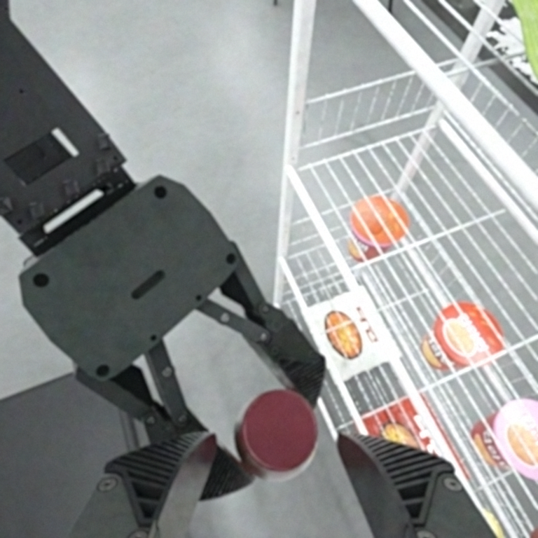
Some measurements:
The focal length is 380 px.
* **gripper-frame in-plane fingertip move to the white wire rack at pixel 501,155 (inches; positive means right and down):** (+4.6, -4.9)
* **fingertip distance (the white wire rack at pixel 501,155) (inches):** 7.0
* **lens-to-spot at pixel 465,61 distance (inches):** 9.5
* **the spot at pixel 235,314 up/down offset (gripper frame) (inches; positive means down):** -1.8
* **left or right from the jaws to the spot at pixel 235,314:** left
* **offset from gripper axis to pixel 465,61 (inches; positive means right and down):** (+4.7, -7.4)
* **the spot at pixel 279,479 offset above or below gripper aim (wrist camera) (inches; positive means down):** +1.7
